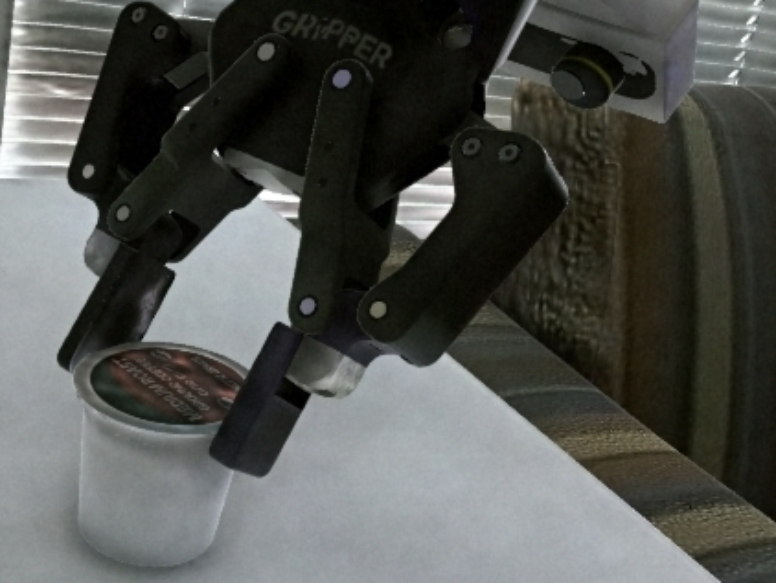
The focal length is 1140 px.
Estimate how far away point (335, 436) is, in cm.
38.4
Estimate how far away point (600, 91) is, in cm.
34.9
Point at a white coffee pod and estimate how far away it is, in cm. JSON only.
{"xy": [160, 460], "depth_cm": 28.3}
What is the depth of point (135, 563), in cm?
29.8
